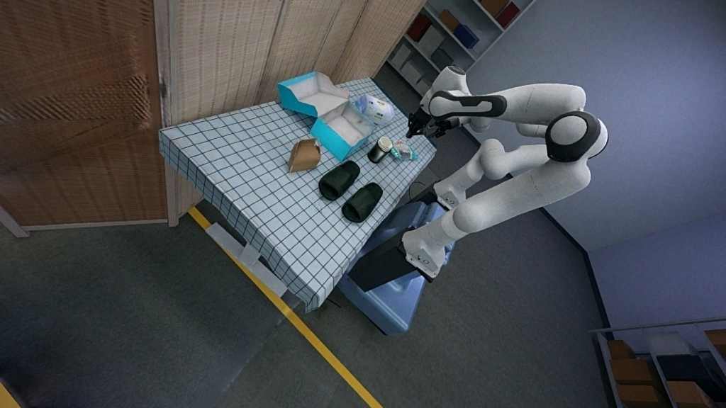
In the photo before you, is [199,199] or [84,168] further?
[199,199]

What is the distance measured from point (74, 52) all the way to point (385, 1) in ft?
5.493

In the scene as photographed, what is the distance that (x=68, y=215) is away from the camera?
97.1 centimetres

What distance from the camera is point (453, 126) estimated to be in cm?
134.7

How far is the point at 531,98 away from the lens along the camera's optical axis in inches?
26.35

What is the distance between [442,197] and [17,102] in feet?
5.039

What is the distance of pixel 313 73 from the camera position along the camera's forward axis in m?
1.189

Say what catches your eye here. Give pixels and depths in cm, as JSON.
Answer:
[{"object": "black sandal", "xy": [341, 176], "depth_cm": 96.2}, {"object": "light blue shoe box", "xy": [313, 90], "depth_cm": 122.0}, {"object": "brown cardboard box", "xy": [298, 161], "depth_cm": 88.1}]

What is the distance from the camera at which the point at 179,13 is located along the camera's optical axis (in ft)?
1.868

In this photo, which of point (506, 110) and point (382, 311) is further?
point (382, 311)

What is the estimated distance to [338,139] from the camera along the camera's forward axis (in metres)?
1.031

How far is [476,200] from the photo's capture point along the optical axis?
759mm

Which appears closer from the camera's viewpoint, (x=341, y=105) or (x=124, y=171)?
(x=124, y=171)

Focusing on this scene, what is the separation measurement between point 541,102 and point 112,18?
3.429 ft

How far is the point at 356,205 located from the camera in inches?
37.15

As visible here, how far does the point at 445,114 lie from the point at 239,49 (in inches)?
29.05

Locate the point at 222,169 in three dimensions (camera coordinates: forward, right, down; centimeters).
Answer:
(77.3, -45.2, -11.0)

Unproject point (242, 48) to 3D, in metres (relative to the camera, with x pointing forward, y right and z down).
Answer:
(0.832, -0.415, -0.538)
